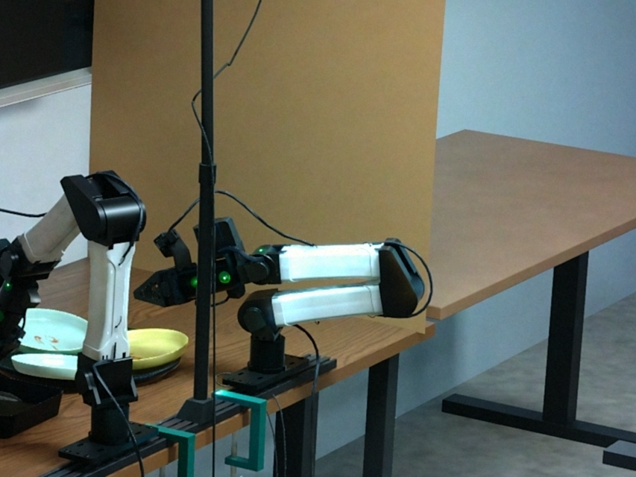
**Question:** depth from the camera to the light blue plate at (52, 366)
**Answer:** 16.0ft.

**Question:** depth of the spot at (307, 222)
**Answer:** 17.5ft.

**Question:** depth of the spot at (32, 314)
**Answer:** 16.6ft.

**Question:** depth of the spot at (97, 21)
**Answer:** 18.1ft.

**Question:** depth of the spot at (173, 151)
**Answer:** 17.9ft.

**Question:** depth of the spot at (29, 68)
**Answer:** 17.8ft.

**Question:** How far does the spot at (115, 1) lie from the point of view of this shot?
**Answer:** 18.0ft.

